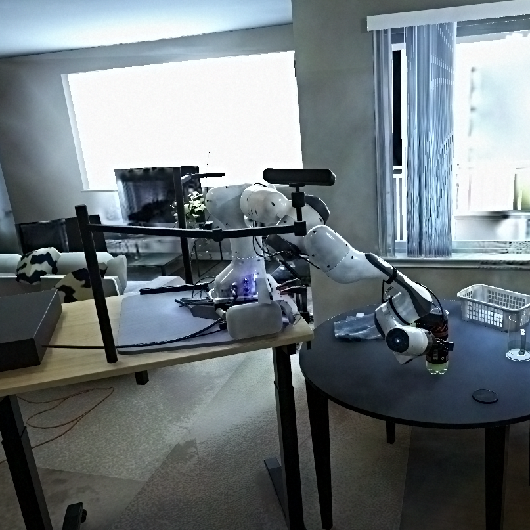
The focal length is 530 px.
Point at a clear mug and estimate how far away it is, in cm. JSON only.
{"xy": [519, 343], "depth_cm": 189.8}
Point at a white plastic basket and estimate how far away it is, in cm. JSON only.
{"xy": [477, 313], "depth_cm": 235.1}
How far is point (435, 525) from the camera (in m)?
2.211
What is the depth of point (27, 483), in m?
1.749
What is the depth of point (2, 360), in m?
1.562
